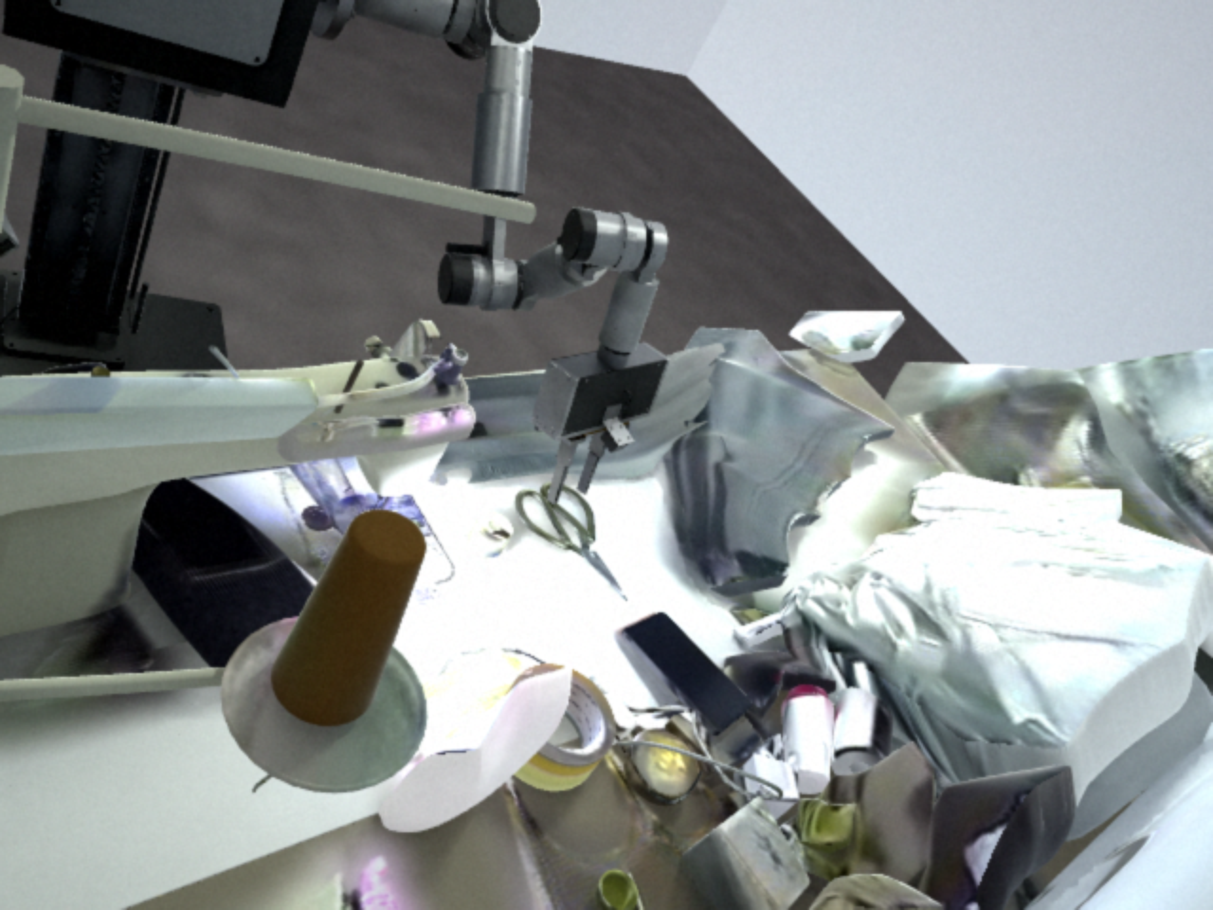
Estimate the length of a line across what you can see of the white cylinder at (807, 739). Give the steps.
Real size ≈ 12.0 cm
Edge pixels: (807, 684), (807, 794)
Apparent size = 794 − 684 = 110 px
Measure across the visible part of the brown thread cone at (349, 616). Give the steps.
Real size ≈ 5.0 cm
Edge pixels: (309, 596), (395, 639)
Apparent size = √((395 − 309)² + (639 − 596)²) = 96 px
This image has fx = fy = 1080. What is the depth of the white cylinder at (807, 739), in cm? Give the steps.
Depth = focal length × real size ÷ apparent size = 1080 × 12.0 ÷ 110 = 117.8 cm
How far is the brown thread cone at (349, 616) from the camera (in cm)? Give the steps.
Depth = focal length × real size ÷ apparent size = 1080 × 5.0 ÷ 96 = 56.2 cm
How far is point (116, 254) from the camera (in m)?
1.64
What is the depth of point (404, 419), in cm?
96.3
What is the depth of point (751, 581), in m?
1.32
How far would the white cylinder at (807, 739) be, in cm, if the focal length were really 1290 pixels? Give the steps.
Depth = focal length × real size ÷ apparent size = 1290 × 12.0 ÷ 110 = 140.7 cm
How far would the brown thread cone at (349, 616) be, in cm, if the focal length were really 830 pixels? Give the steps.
Depth = focal length × real size ÷ apparent size = 830 × 5.0 ÷ 96 = 43.2 cm
